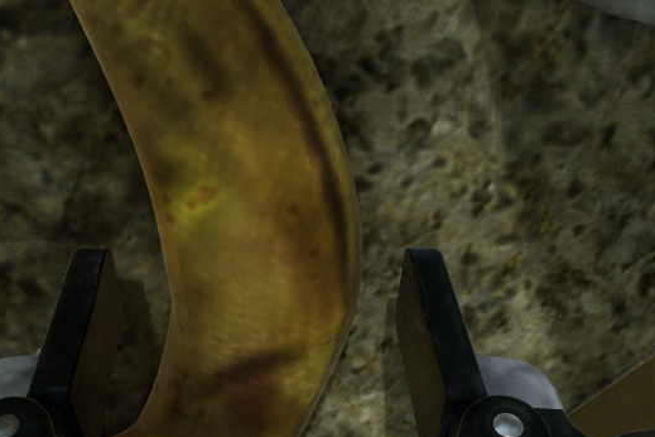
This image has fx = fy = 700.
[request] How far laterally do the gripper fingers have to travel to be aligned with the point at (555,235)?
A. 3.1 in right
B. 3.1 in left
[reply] A. 3.1 in right
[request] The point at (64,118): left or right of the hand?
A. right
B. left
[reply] B. left
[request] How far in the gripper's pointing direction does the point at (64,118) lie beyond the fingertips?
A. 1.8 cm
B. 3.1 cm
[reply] A. 1.8 cm
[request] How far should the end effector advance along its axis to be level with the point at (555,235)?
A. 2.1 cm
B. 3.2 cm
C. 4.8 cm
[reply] B. 3.2 cm
